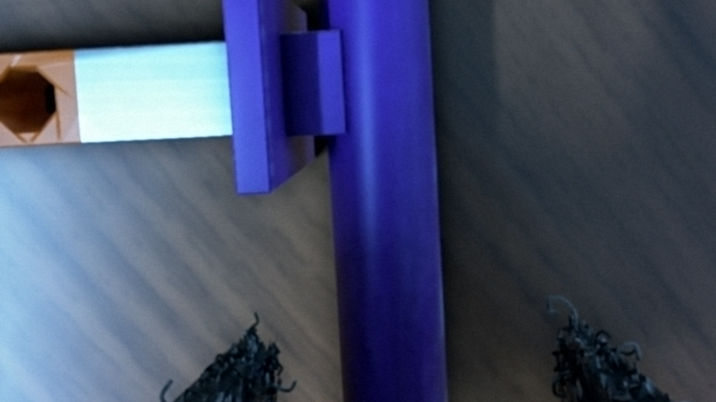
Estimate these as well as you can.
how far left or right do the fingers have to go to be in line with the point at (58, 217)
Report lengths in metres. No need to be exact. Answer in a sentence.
The sideways correction needed to align the end effector with the point at (58, 217) is 0.06 metres to the left.
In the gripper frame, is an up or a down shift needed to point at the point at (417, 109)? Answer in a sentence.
In the gripper's frame, the vertical direction toward the point at (417, 109) is up.
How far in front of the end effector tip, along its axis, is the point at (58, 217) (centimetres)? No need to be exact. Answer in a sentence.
The forward offset of the point at (58, 217) from the gripper's fingertips along the gripper's axis is 2 centimetres.
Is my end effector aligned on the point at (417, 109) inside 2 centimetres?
No.
